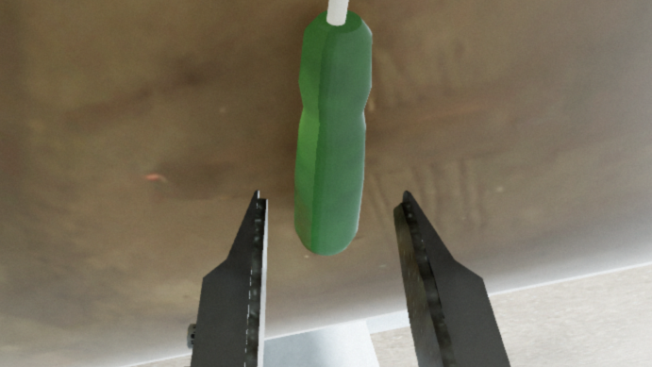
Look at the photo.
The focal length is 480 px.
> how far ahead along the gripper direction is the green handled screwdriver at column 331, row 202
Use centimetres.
about 0.9 cm
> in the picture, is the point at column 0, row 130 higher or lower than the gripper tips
higher
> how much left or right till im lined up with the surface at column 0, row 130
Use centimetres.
left: 11.2 cm
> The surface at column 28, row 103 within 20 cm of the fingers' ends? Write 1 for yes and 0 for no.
1
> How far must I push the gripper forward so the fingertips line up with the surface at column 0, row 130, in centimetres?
about 3.1 cm
